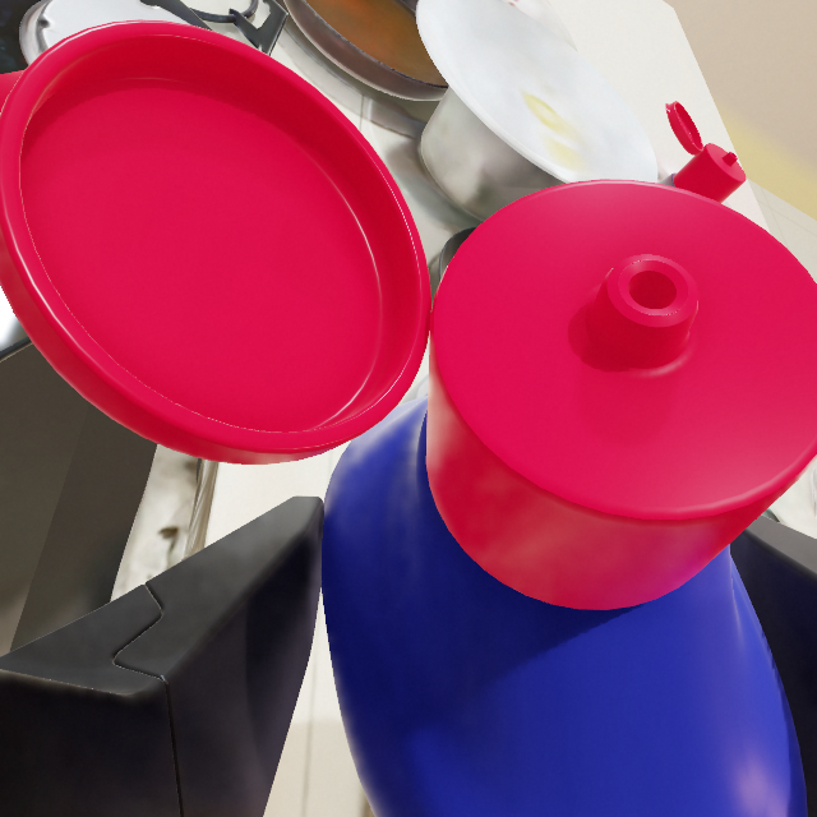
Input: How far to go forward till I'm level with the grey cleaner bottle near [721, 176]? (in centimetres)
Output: The grey cleaner bottle near [721, 176] is 25.8cm ahead.
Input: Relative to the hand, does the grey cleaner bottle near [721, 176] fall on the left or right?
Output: Looks like right.
